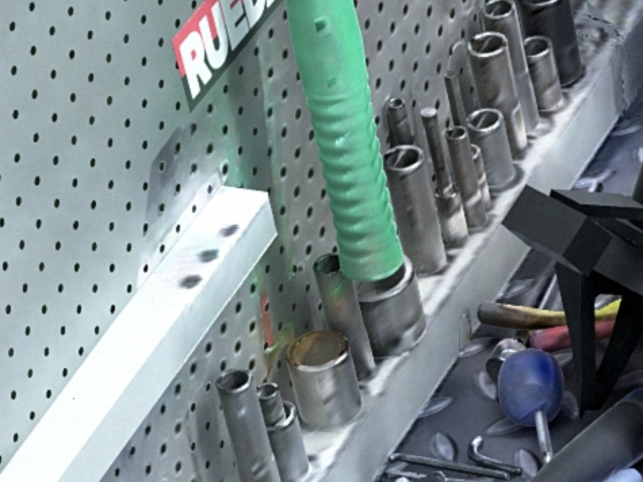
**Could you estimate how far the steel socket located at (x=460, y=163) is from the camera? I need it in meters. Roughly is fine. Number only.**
2.3

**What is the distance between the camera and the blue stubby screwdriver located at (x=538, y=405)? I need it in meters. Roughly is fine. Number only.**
2.2

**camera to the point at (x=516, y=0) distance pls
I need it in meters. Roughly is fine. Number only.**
2.3

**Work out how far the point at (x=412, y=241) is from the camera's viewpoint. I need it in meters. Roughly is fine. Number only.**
2.2

